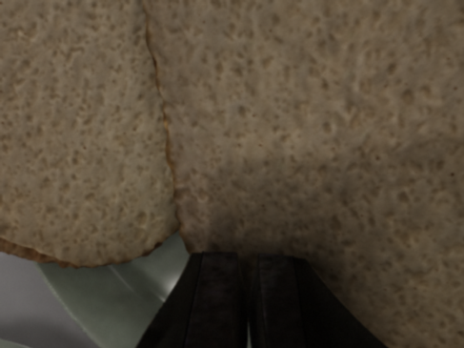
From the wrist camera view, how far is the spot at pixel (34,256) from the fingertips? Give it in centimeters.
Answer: 6.6 cm
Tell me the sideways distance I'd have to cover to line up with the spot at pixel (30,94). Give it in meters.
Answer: 0.059 m left
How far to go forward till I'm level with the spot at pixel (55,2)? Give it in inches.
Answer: 0.7 in
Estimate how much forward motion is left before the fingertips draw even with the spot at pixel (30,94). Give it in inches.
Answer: 0.6 in
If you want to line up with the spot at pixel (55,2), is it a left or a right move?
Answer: left
